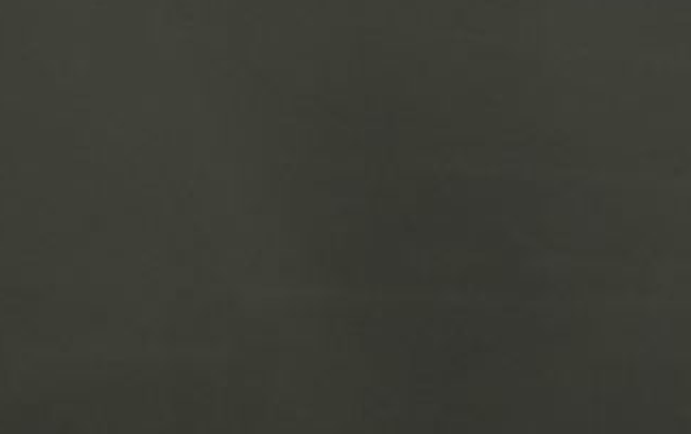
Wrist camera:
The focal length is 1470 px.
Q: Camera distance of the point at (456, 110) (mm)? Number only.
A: 159
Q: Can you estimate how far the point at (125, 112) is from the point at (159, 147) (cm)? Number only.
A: 0.5
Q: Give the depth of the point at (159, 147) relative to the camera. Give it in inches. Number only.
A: 5.7
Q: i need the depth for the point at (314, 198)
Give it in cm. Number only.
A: 15.0
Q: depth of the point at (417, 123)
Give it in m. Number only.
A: 0.157
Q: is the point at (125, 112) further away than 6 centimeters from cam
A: Yes
